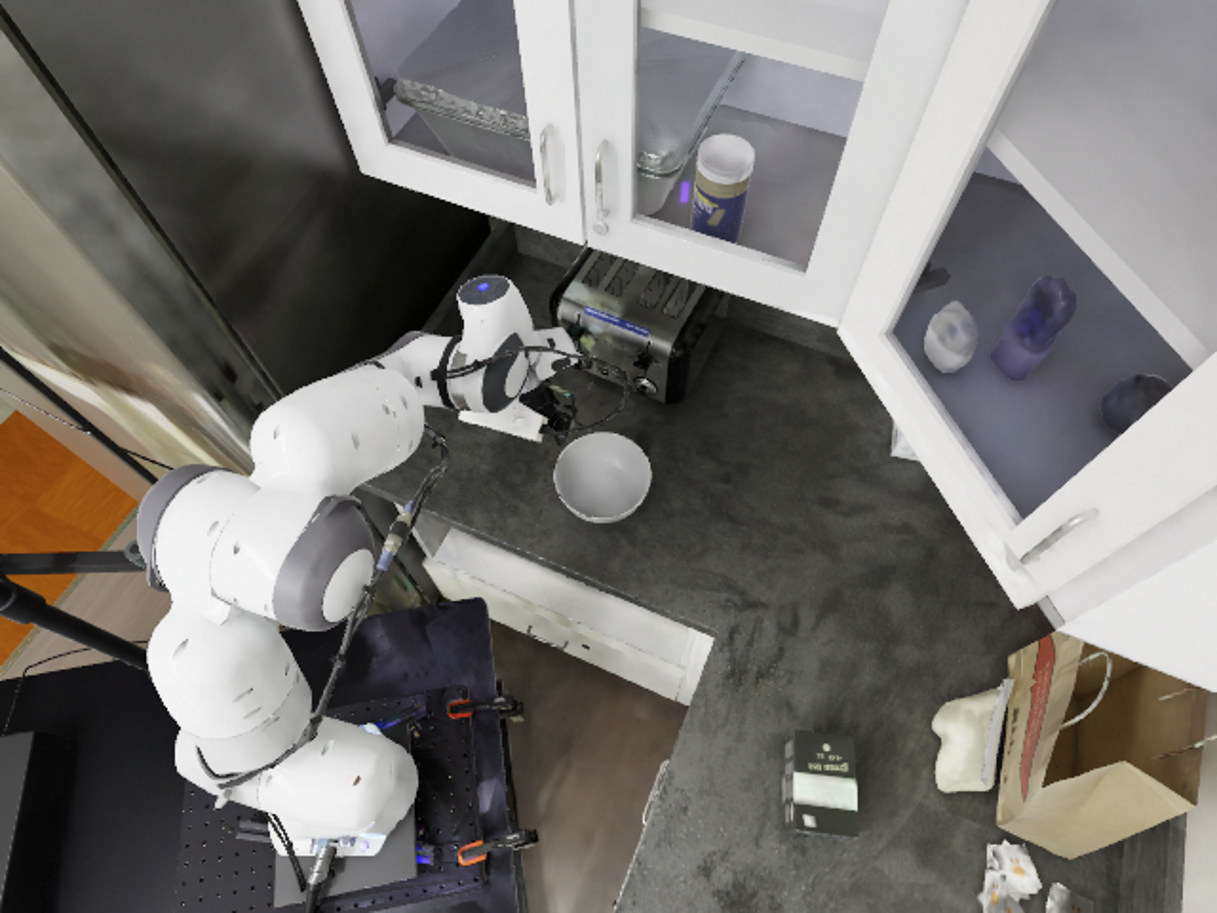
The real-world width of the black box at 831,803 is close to 10 centimetres.
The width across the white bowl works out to 17 centimetres.
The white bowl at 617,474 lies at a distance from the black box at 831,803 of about 63 centimetres.
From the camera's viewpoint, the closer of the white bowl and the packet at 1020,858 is the packet.
